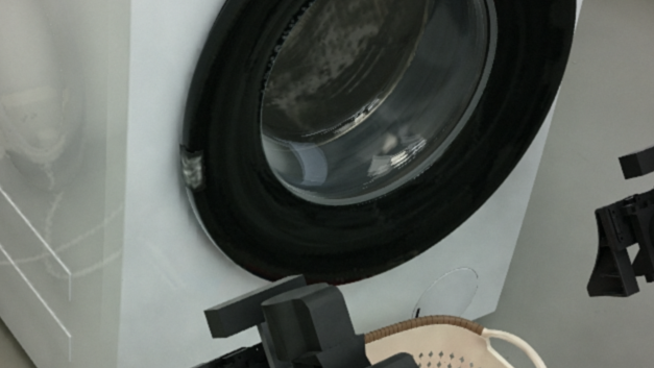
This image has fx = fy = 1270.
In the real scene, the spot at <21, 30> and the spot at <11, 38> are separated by 3 cm, point to point.
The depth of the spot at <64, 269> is 138 cm.
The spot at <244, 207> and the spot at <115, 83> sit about 20 cm from each other.
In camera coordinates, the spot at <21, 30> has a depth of 131 cm.
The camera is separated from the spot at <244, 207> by 128 cm.
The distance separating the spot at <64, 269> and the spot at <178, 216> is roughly 19 cm.
